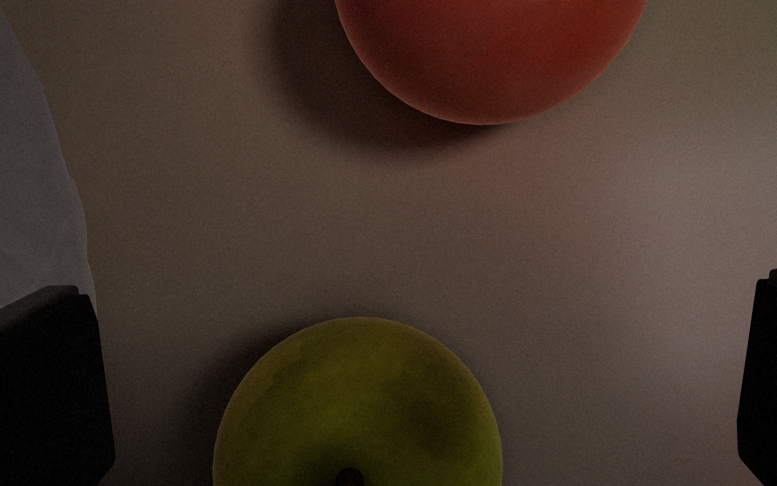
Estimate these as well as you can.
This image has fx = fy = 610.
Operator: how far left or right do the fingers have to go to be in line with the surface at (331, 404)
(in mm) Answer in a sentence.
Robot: To be in line with the surface at (331, 404), the fingertips should slide 17 mm left.
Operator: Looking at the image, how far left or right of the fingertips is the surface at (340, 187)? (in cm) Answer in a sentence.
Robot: In the left-right direction, the surface at (340, 187) is displaced from the claw by 2.2 cm left.
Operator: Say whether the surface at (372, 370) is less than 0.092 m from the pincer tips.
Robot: yes
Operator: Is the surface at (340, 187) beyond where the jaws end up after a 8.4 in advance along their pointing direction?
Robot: no
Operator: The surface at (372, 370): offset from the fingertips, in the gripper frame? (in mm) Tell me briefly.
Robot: It's 9 mm left, 21 mm down and 43 mm forward.
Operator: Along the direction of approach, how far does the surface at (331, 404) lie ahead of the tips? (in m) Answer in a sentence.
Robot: The forward distance from the fingertips along the gripper's axis to the surface at (331, 404) is 0.039 m.
